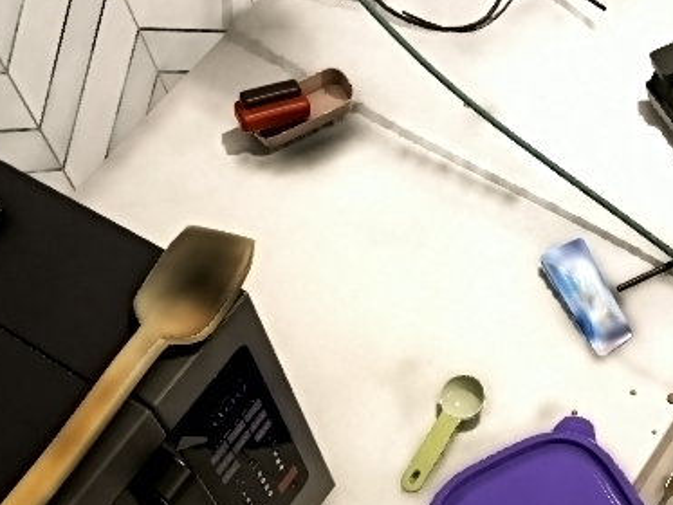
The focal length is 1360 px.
Camera distance of the spot at (359, 321)?
(A) 1286 mm
(B) 2541 mm

(A) 1286 mm

camera to the wooden spatula @ (192, 303) distance pls
(A) 463 mm
(B) 910 mm

(B) 910 mm

Are the camera and the green measuring spoon @ (466, 390) separated by more than 3000 mm?
(A) No
(B) Yes

(A) No

How much distance separates the camera from the spot at (430, 455)?
(A) 1903 mm
(B) 3060 mm
(C) 4919 mm
(D) 1184 mm

(D) 1184 mm

